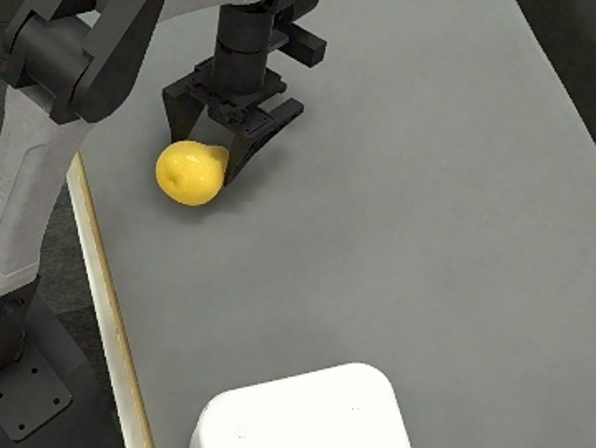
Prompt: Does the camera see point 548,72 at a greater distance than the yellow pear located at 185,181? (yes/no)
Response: yes

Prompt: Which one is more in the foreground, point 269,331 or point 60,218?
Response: point 269,331

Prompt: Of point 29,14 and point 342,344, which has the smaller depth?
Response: point 29,14

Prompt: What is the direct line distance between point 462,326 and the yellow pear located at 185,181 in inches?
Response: about 13.3 inches

